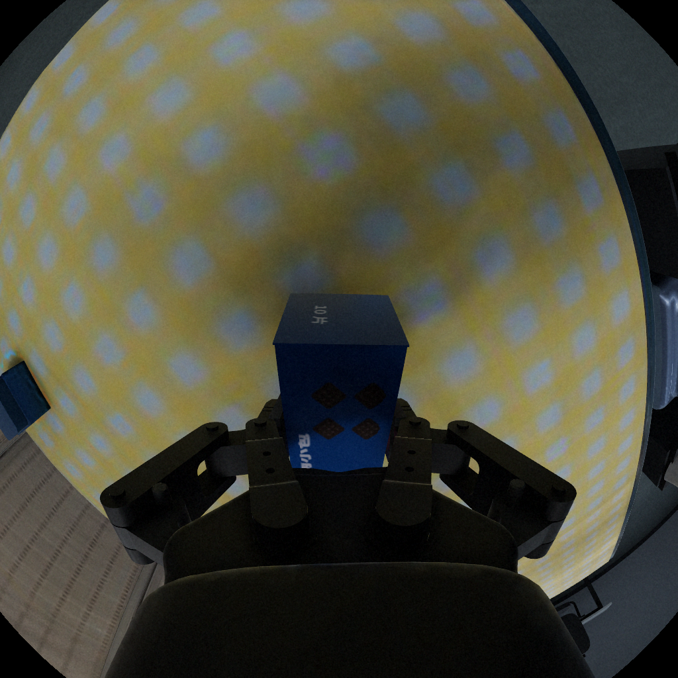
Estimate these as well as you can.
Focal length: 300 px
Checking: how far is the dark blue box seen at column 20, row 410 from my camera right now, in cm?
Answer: 18.1cm
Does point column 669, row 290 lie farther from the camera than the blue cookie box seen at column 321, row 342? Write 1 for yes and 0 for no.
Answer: 1
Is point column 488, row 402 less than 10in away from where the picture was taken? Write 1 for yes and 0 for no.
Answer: 1
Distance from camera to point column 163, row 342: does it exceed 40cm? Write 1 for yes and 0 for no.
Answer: 0
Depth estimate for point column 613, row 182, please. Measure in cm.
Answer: 15.0cm
